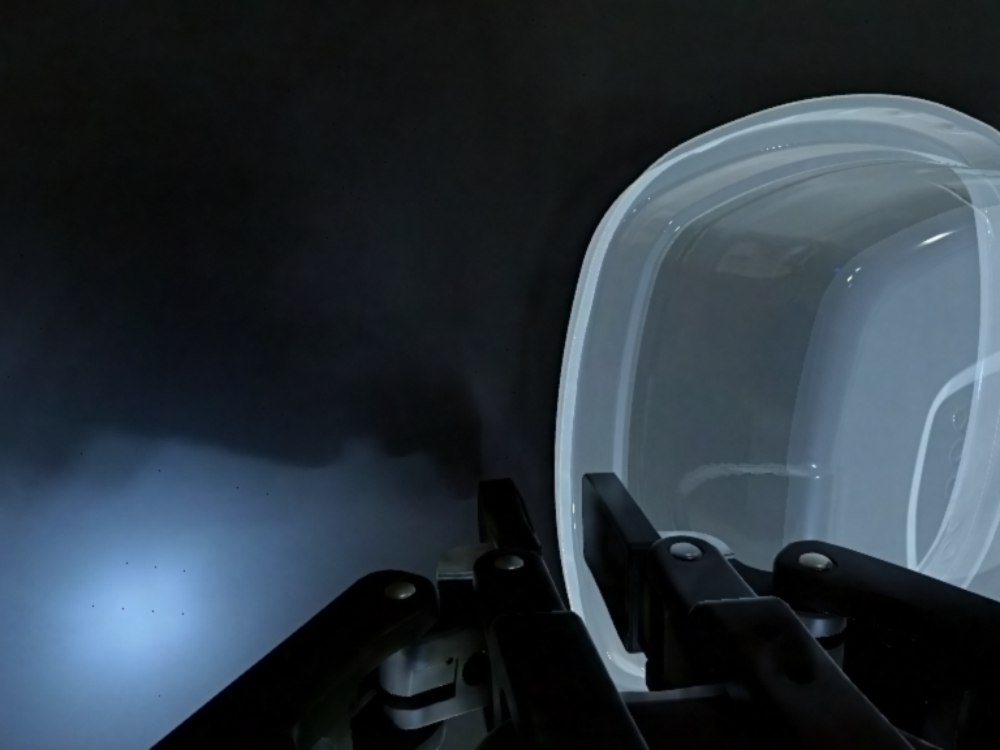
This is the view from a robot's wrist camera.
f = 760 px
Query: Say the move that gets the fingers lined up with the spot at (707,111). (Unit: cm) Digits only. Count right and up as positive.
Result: [4.6, 9.0]
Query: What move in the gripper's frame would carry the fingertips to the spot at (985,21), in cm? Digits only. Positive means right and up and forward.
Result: [14.0, 11.9, 7.7]
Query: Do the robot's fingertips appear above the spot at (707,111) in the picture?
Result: no
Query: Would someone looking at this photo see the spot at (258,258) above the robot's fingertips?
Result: yes
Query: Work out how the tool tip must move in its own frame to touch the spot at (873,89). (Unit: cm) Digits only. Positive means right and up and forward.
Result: [10.0, 9.8, 6.2]
